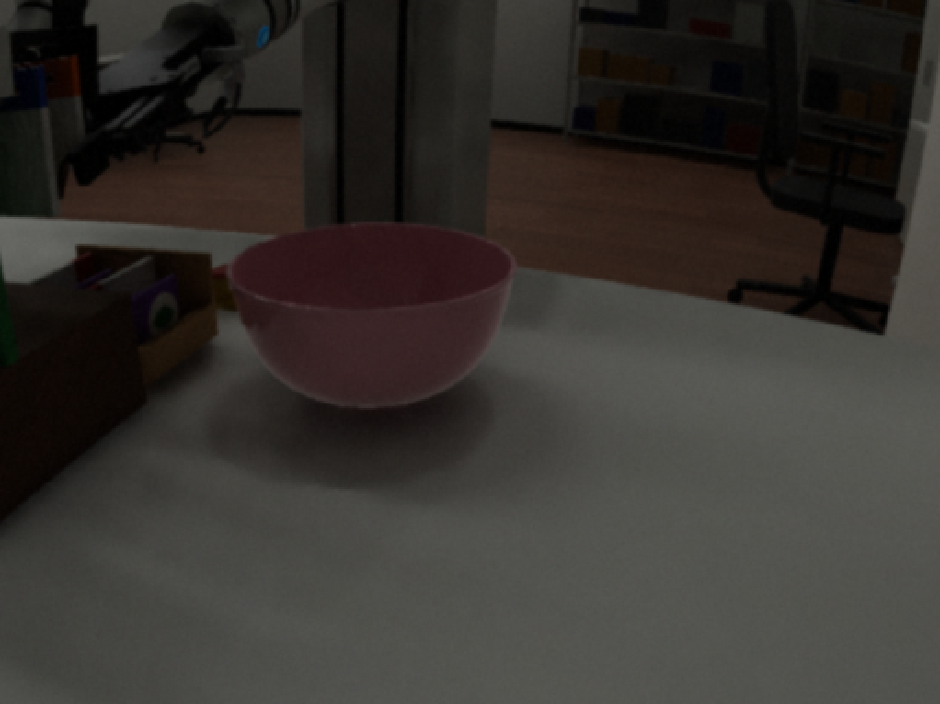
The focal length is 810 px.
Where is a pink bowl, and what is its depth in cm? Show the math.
Location: (400, 350)
Opposite edges: (239, 317), (502, 317)
Size in the image = 502 - 239 = 263 px
True size: about 12.7 cm
Depth = focal length * true size / size in the image = 810 * 12.7 / 263 = 39.1 cm
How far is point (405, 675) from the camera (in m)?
0.262
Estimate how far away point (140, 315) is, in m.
0.420
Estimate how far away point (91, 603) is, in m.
0.277
